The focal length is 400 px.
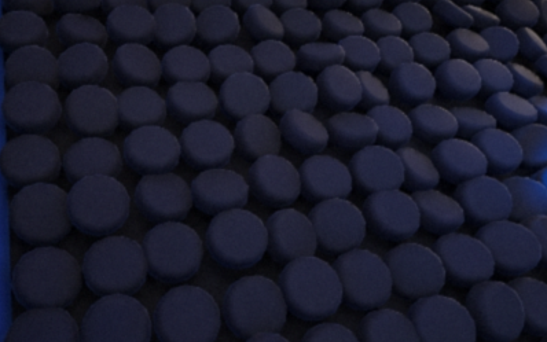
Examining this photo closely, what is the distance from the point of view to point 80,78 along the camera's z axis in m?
0.237

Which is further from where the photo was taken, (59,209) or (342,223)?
(342,223)

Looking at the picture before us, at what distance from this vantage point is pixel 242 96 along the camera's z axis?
26.8cm

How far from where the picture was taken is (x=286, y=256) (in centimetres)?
22.3

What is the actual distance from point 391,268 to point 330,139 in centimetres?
9.3

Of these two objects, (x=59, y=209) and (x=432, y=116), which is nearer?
(x=59, y=209)

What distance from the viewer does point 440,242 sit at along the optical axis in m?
0.268

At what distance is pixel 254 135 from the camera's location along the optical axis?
262 mm

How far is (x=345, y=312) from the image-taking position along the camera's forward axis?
237 millimetres

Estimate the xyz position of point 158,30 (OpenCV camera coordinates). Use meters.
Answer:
(-0.082, -0.098, 0.281)

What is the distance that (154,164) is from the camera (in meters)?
0.223

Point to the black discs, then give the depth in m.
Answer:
(338, 135), 0.285 m

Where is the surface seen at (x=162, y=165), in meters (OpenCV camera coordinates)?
(-0.065, -0.003, 0.225)

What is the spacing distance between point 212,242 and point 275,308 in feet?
0.155

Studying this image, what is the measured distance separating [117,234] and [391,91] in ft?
0.786

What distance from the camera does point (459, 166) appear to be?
29.2 cm

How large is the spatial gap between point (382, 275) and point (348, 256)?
2.1 cm

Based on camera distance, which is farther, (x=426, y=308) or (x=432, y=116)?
(x=432, y=116)
